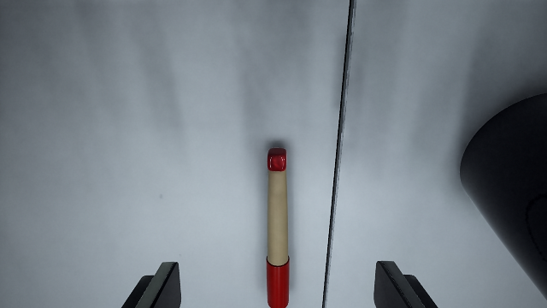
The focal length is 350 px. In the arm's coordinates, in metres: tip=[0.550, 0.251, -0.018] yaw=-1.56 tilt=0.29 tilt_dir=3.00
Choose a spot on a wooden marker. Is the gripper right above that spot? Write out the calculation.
Wooden marker: pixel (278, 171)
Spot straight below the gripper: (280, 195)
Error right in the picture: about -0.002 m
Error up in the picture: about 0.016 m
Picture right, in the arm's axes = (cos(yaw), sin(yaw)) = (cos(-1.56), sin(-1.56)) = (0.011, -1.000)
Picture up, in the arm's axes = (-sin(yaw), cos(yaw)) = (1.000, 0.011)
Move = error right * picture right + error up * picture up = -0.002 * (0.011, -1.000) + 0.016 * (1.000, 0.011) = (0.016, 0.002) m
Goal = tip + move = (0.550, 0.251) + (0.016, 0.002) = (0.566, 0.253) m
Distance to move = sqrt(0.016^2 + 0.002^2) = 0.016 m
Lined up (within 0.02 m)? 0.016 < 0.02, so yes
